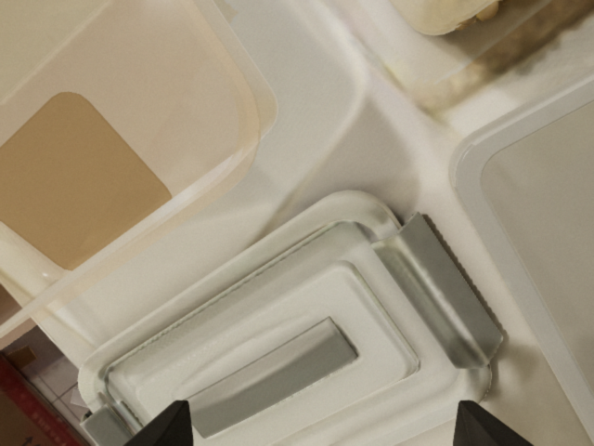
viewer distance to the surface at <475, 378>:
270 mm
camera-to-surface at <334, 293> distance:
274 mm
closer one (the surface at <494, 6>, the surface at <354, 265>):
the surface at <494, 6>
